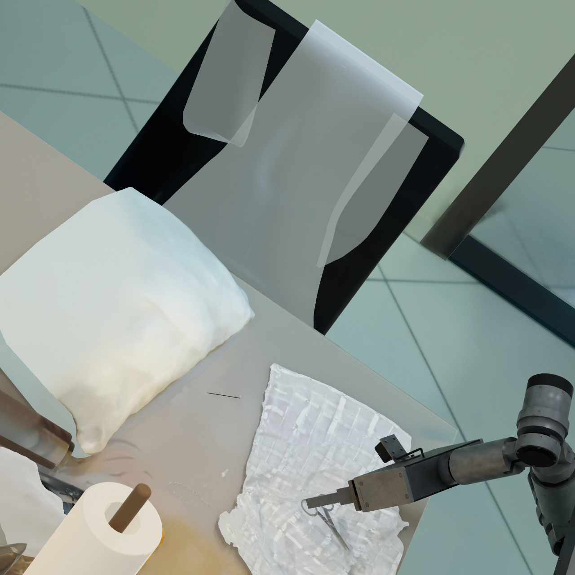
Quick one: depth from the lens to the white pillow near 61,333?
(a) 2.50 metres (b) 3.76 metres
(a) 2.50 metres
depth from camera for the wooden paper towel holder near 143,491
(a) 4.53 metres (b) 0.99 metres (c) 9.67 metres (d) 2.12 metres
(d) 2.12 metres
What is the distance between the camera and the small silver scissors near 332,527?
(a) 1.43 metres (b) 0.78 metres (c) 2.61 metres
(c) 2.61 metres
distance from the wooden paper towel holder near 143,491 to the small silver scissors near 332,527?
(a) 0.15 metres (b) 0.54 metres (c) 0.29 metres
(b) 0.54 metres
